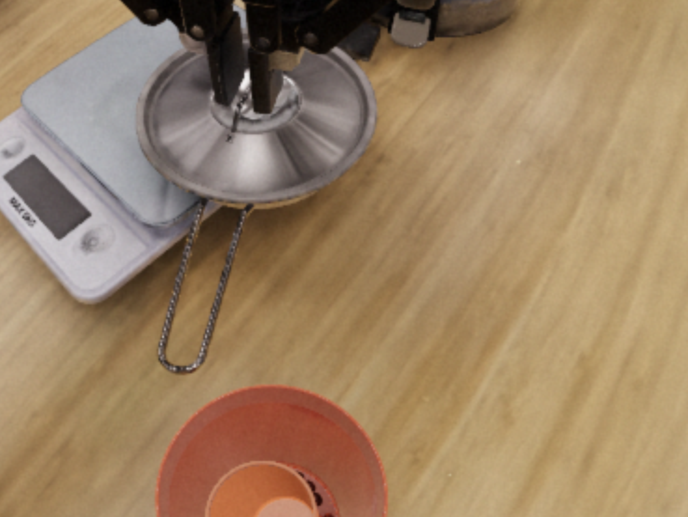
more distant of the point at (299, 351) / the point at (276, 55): The point at (299, 351).
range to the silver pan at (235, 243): 10.9 inches.
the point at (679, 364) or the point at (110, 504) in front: The point at (110, 504).
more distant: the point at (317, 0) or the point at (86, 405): The point at (86, 405).
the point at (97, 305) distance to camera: 12.4 inches.
